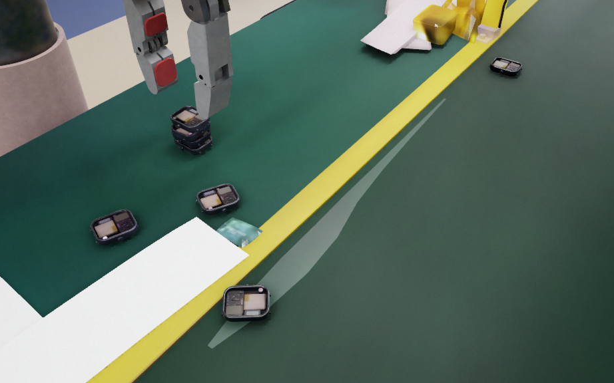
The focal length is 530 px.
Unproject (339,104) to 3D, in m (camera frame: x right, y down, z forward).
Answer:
(0.048, -0.127, 0.770)

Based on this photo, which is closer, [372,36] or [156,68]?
[156,68]

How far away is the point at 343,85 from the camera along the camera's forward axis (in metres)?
0.810

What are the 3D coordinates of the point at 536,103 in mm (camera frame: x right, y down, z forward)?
(340, -131, 783)

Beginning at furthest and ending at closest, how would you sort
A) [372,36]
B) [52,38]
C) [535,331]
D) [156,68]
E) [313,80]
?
[372,36], [313,80], [52,38], [156,68], [535,331]

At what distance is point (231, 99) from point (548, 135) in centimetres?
44.9

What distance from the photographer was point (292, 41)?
0.915m

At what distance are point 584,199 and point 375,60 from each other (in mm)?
396

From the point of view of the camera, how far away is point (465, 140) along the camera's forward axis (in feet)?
2.338

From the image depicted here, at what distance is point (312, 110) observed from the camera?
0.759m

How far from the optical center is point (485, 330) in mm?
494

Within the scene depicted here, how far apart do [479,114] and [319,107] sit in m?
0.230

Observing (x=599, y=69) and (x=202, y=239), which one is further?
(x=599, y=69)

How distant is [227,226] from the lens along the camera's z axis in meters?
0.582

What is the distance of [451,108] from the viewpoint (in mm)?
771

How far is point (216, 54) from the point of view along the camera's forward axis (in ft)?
1.836

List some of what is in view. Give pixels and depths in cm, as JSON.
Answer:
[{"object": "watch case", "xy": [505, 68], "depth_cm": 84.5}, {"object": "white paper sheet", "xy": [142, 286], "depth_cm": 51.8}]

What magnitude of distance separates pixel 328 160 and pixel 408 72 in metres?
0.261
